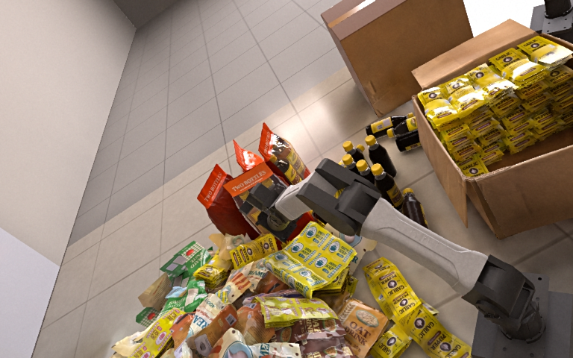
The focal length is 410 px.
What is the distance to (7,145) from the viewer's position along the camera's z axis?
2.335 m

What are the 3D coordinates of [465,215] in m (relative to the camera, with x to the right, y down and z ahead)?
(0.424, 0.085, 0.977)

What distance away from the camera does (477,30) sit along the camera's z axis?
1690 mm

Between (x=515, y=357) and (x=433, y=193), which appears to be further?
(x=433, y=193)

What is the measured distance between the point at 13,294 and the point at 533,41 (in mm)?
2190

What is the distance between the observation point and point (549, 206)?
0.862 m

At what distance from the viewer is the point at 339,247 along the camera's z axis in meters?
1.161

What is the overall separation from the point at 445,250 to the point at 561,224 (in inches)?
19.86

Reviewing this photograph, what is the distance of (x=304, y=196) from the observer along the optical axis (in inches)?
28.64

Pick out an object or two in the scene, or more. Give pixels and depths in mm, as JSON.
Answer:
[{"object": "yellow sachet strip", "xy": [386, 289], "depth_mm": 1073}, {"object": "yellow soup mix strips", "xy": [278, 315], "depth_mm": 940}]

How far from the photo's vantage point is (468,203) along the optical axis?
1.152 meters

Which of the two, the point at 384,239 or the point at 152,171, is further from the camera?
the point at 152,171

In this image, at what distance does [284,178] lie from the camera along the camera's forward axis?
1313 millimetres

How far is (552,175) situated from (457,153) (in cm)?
31.6

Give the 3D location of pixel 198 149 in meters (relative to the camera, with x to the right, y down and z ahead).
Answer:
(-0.483, -0.162, 2.280)

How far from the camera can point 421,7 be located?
1.394 metres

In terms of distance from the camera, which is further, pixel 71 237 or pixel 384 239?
pixel 71 237
